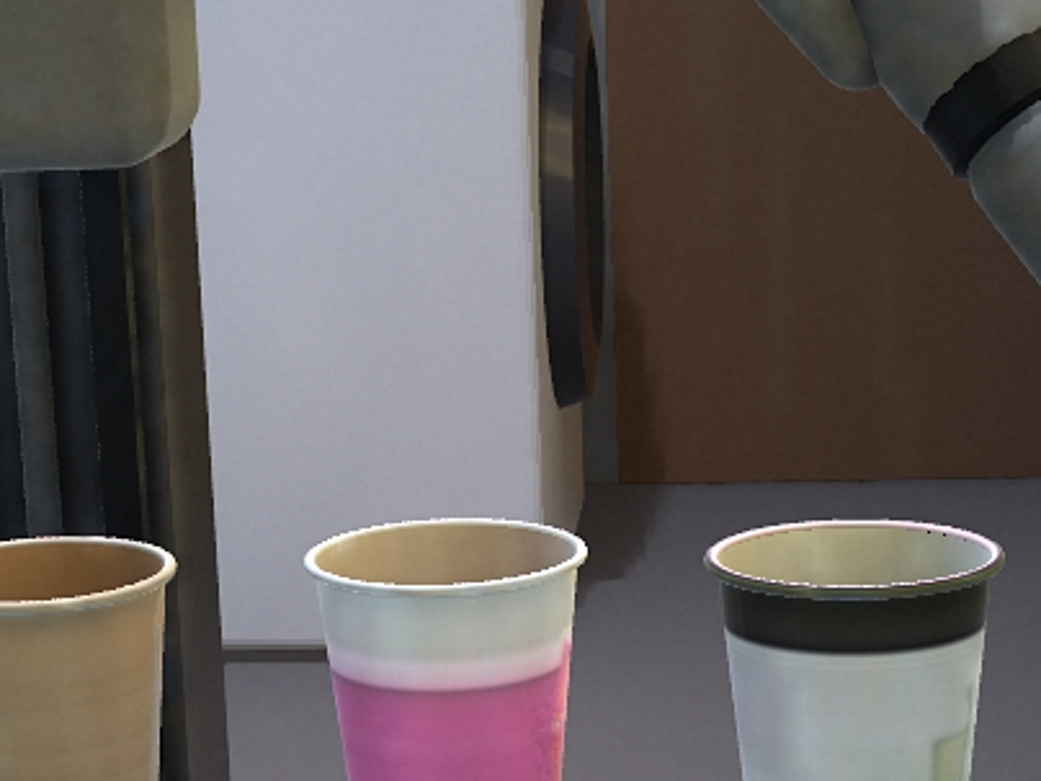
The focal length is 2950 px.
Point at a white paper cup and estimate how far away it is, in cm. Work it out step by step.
Position in the image: (436, 596)
Endpoints: (337, 716), (566, 716)
Size in the image = 566 - 337 = 229 px
Physical size: about 6.1 cm
Depth = focal length * physical size / size in the image = 2950 * 6.1 / 229 = 78.6 cm
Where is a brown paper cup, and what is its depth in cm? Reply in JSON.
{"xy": [16, 748], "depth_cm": 78.9}
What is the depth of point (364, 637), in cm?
77.0
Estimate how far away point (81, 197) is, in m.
1.17
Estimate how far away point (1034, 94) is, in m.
1.00
